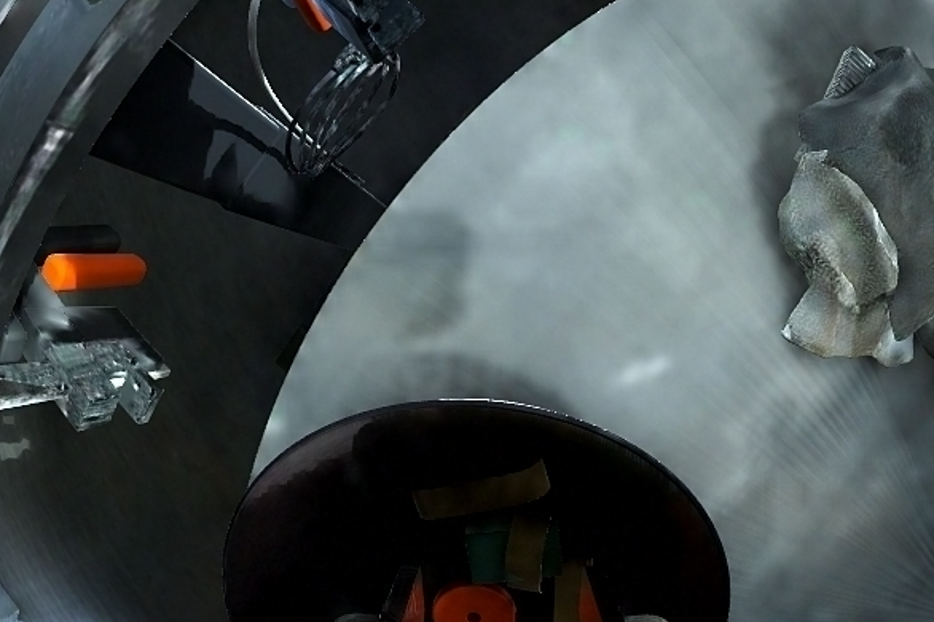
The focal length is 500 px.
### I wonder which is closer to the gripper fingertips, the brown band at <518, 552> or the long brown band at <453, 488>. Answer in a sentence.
Between the brown band at <518, 552> and the long brown band at <453, 488>, the end effector is closest to the brown band.

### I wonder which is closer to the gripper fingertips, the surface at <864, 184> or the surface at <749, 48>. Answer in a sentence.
Between the surface at <864, 184> and the surface at <749, 48>, the end effector is closest to the surface at <864, 184>.

